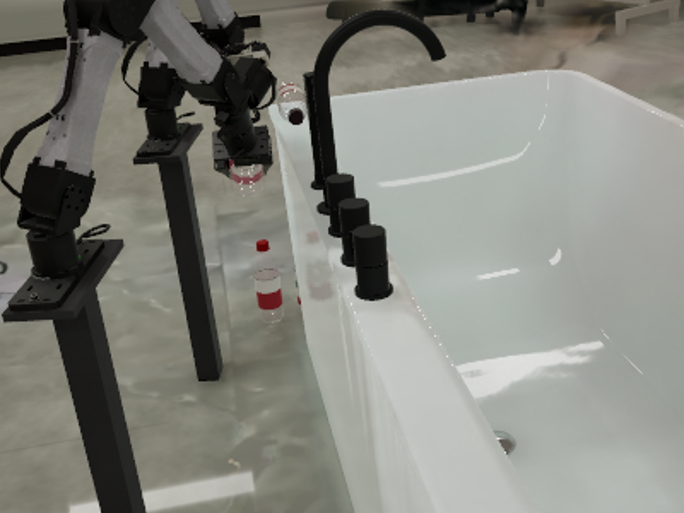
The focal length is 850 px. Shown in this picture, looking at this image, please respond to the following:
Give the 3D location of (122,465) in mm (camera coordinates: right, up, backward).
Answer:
(-334, -318, -1308)

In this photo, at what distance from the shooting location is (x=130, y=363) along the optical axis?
6.834 feet

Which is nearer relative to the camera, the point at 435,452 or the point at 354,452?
the point at 435,452

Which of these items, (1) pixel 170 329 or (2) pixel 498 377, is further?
(1) pixel 170 329

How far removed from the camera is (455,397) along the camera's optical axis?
85.4 centimetres

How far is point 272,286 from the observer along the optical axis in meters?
2.15

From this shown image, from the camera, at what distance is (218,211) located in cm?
295.7

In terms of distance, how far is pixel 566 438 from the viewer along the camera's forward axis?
5.030 ft

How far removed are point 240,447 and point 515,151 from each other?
949mm

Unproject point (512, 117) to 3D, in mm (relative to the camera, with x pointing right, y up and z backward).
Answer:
(413, 339, -2038)

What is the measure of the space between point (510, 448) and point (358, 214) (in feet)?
2.05

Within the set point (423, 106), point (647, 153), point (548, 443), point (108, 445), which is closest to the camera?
point (108, 445)

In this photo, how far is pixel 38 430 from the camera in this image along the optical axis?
1865 mm

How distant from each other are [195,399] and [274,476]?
0.34 m

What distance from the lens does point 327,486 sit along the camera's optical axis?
1614mm

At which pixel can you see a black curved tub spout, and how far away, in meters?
[428,35], 1.249 meters

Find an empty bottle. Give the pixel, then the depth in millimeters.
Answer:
[262,267], 2128 millimeters

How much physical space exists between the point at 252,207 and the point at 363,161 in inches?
40.54

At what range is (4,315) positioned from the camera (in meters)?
1.10
